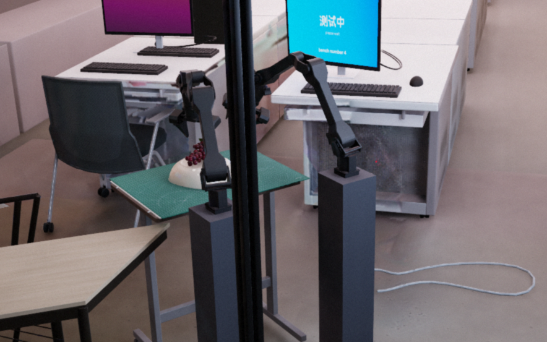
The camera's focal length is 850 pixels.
How far back from the lens is the chair located at [91, 106]? Report lengths in metres. approx. 4.13 m
How far back from the lens is the point at [85, 301]? Report lengths in metres. approx. 2.37 m
How far back from the lens is the point at [184, 88]? Report lengths in metres. approx. 2.96 m
How far back from the lens is the point at [286, 206]? Report lengths in metres. approx. 4.68 m
How far back from the lens is the point at [90, 126]? Report lengths in metres. approx. 4.18 m
How far back from the lens is the point at [313, 333]? Report lengths in metres. approx. 3.47 m
